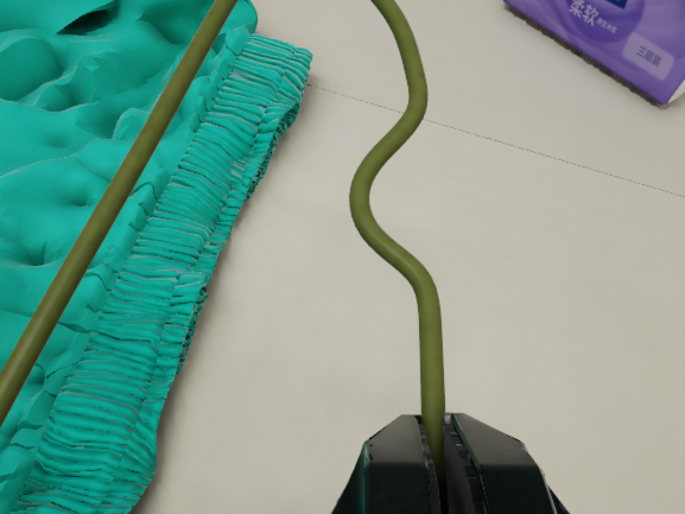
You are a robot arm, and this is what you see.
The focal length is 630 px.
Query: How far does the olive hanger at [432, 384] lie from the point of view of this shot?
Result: It's 10.5 cm away.
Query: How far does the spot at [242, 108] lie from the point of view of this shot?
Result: It's 28.4 cm away.
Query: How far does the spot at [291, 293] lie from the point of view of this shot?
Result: It's 24.7 cm away.
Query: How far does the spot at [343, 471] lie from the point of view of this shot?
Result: It's 20.5 cm away.
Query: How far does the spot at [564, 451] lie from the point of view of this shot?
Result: It's 22.1 cm away.
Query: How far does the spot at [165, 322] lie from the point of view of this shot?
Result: It's 21.9 cm away.
